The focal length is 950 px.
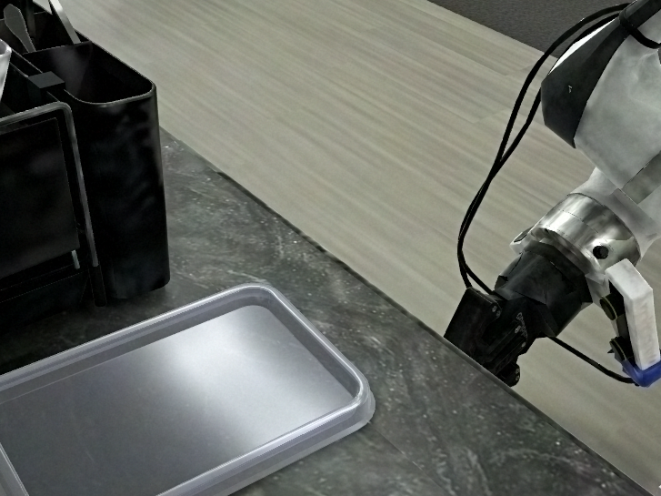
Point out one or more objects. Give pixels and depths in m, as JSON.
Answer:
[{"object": "grey flat utensil", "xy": [21, 30], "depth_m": 0.692}, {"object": "container lid", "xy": [158, 453], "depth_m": 0.574}, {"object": "flat narrow utensil", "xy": [64, 28], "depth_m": 0.666}]

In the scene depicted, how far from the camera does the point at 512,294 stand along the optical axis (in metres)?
0.788

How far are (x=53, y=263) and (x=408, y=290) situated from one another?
1446 mm

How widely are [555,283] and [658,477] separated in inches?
40.78

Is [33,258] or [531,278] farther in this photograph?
[531,278]

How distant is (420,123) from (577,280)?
77.17 inches

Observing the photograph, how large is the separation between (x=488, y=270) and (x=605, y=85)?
1438 millimetres

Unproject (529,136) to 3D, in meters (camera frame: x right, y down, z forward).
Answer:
(0.563, -0.314, 2.660)

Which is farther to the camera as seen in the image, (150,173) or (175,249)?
(175,249)

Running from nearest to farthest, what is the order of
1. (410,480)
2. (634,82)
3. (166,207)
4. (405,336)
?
(410,480) → (405,336) → (634,82) → (166,207)

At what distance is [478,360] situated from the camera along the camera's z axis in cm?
78.8

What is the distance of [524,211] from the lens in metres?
2.355

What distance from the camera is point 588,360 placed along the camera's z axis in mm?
925

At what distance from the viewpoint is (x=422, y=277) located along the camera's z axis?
7.014 feet

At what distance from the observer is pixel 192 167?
842 mm

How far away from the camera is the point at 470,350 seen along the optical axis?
771 mm

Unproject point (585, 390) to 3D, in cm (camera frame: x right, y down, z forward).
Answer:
(49.9, 28.0, 184.8)

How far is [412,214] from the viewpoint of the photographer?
2341mm
